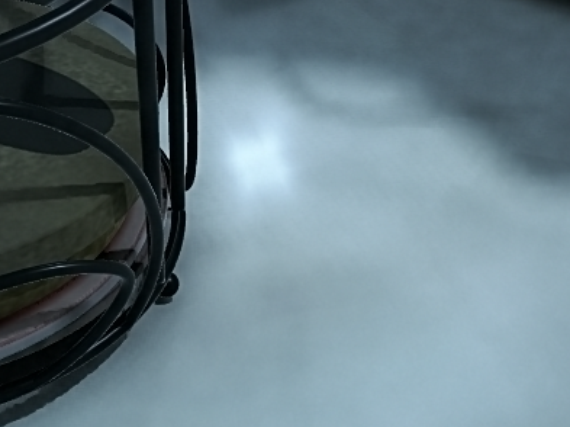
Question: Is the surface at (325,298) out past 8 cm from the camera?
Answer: Yes

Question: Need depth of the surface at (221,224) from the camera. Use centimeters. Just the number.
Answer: 21.4

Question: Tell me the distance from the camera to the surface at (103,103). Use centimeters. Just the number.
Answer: 18.0

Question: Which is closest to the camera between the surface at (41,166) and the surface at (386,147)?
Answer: surface at (41,166)

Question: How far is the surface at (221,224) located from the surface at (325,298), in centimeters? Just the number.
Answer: 3.5

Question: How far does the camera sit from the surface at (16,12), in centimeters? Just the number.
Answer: 20.6

